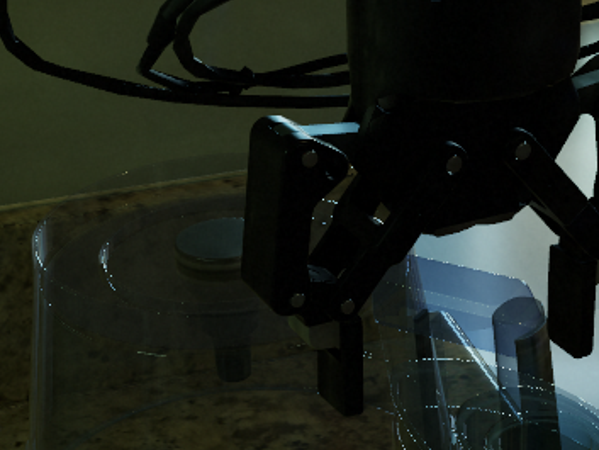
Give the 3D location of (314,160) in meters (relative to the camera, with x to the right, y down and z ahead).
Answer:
(0.005, -0.020, 0.556)

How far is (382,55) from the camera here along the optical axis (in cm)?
55.6

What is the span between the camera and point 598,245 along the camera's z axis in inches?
24.38

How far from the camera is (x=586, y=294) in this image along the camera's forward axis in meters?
0.628

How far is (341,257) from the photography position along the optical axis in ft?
1.978

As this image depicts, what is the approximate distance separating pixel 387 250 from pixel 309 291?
0.093ft

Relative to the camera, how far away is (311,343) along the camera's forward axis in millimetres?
589

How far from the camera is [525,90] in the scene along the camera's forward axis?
21.80 inches

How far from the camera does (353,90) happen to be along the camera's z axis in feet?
1.888

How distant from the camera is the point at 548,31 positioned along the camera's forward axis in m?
0.550

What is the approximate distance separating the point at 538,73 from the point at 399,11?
0.155 ft

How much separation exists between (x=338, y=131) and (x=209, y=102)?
11.6 centimetres

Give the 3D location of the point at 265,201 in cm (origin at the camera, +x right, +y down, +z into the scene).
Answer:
(-1.1, -0.7, 56.8)

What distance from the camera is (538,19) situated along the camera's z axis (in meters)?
0.546

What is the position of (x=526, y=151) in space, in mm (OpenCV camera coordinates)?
(74, -24, 586)
